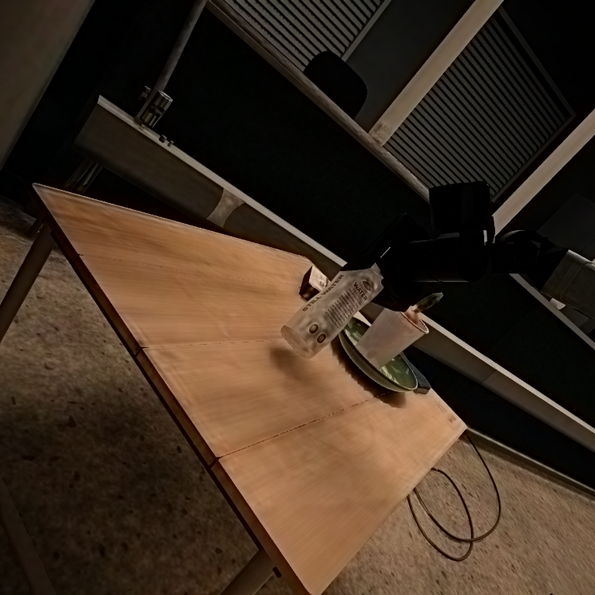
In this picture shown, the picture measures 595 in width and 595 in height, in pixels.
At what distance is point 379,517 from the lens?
0.564 metres

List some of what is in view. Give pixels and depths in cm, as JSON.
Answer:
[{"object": "orange carrot", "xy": [410, 311], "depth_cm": 88.1}, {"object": "white bottle", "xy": [328, 317], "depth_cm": 69.2}]

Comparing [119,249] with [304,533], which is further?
[119,249]

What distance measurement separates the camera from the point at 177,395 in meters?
0.491

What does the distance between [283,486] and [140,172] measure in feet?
3.313

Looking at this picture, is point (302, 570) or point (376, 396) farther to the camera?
point (376, 396)

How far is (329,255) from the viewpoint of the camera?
63.39 inches

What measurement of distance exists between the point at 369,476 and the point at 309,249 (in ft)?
3.242

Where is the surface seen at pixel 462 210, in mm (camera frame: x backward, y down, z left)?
(-575, -104, -198)

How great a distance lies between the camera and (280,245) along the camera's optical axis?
1495 mm

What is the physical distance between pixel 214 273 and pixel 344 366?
0.284m

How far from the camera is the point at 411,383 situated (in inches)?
37.16

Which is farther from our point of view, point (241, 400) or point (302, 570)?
point (241, 400)

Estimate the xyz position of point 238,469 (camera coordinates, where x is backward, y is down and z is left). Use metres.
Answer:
(-0.466, 0.167, 0.058)

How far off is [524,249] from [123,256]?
0.499m

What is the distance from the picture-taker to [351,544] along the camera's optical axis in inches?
19.40

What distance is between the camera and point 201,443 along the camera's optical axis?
46.7cm

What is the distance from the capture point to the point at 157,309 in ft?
1.947
